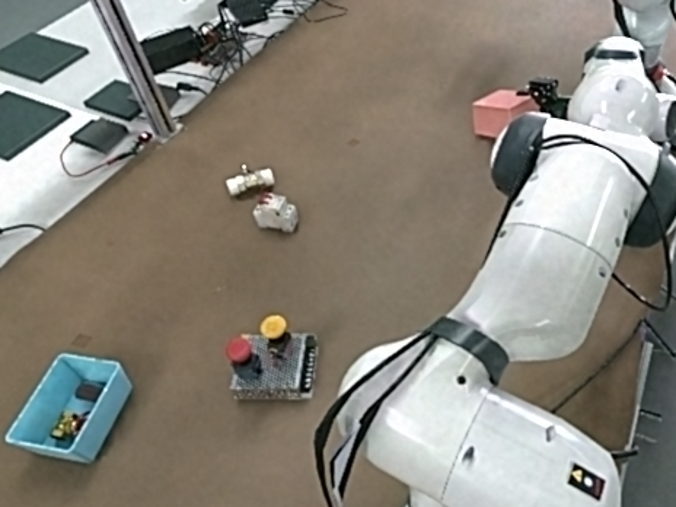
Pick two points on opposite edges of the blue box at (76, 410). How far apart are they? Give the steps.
Physical span ≈ 12.3 cm
Edges: (37, 389), (110, 428)
Span in the image = sqrt((110 - 37)^2 + (428 - 389)^2) = 83 px
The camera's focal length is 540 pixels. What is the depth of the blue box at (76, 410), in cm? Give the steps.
Depth = focal length * physical span / span in the image = 540 * 12.3 / 83 = 80.0 cm
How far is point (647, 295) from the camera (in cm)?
99.4
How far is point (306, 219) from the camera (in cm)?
113.7
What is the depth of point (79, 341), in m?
0.96
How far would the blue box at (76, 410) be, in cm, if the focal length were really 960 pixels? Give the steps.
Depth = focal length * physical span / span in the image = 960 * 12.3 / 83 = 142.3 cm
